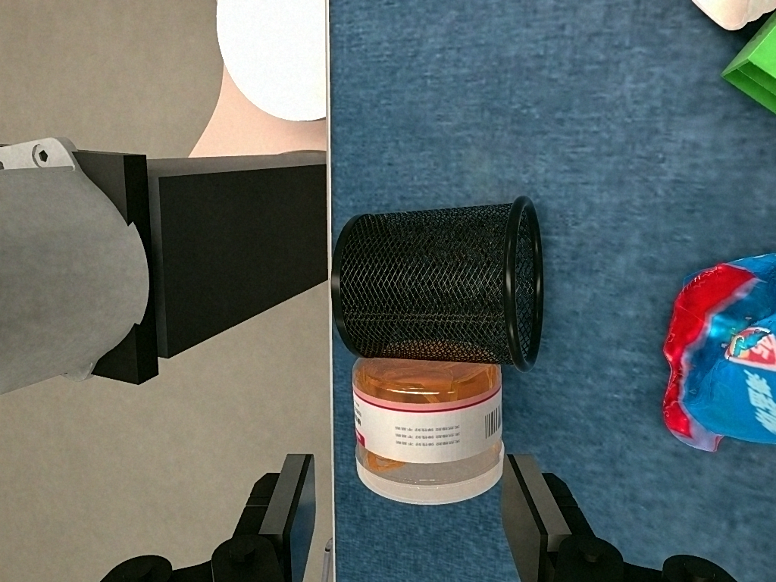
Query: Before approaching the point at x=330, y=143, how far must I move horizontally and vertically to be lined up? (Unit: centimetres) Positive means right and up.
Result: [-4.2, +9.4]
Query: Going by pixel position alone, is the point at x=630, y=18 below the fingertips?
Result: no
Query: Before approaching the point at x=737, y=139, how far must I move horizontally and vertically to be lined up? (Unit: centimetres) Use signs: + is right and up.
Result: [+17.0, +9.5]
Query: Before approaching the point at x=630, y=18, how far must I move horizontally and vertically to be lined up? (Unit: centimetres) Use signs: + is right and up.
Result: [+11.8, +15.5]
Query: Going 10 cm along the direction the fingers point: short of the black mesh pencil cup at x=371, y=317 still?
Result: yes
